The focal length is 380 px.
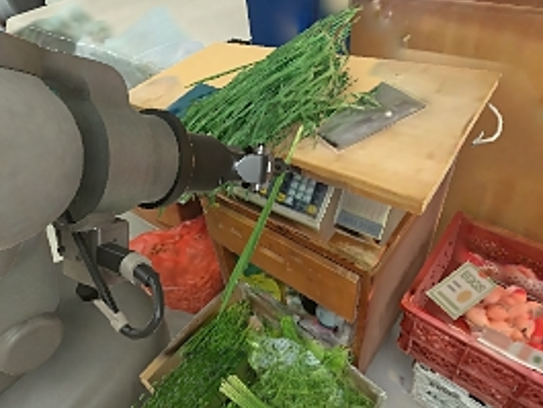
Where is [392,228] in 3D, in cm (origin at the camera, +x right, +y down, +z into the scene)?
(22.8, 3.6, 73.5)

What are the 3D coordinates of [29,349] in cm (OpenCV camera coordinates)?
(-53.4, 30.7, 86.8)

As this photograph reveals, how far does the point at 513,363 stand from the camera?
761 mm

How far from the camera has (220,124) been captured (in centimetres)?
59.8

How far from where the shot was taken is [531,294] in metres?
1.059

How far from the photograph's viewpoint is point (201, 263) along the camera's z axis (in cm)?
130.1

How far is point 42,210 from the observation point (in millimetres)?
176

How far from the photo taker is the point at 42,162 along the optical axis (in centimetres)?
16.5

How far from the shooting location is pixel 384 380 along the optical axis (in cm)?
111.6

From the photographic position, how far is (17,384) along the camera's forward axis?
925mm

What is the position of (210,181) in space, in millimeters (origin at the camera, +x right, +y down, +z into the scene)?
(-49, -22, 299)

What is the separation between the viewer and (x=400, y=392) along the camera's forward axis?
3.580ft
